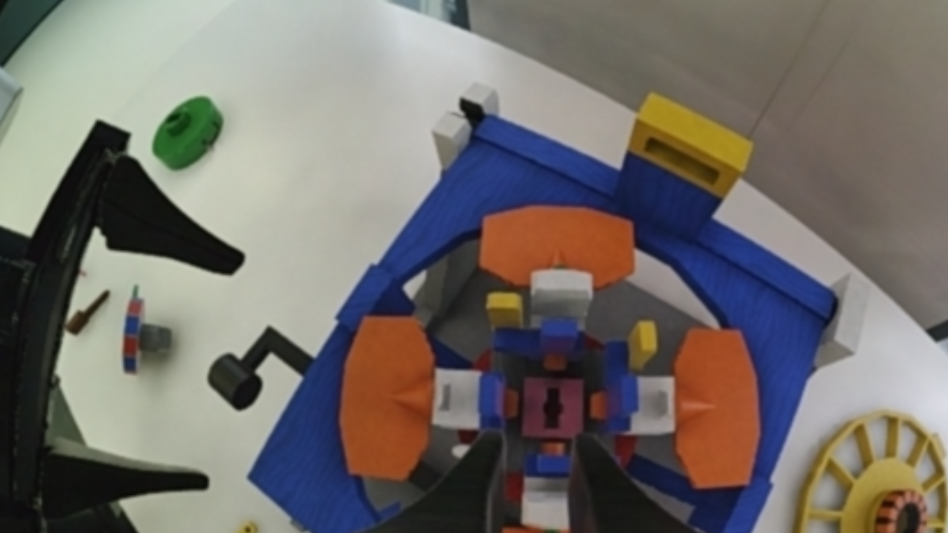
**Question:** Is the closest approach of the TCP's axis to the blue block at (623, 397) within 2 inches? (yes/no)
**Answer:** yes

**Question:** With respect to the gripper, is the surface at (220, 473) located on the left or on the right?
**Answer:** Left.

**Question:** From the fingertips, how far forward (along the gripper axis) is the blue block at (623, 397)?
**Answer:** Something like 1.9 inches.

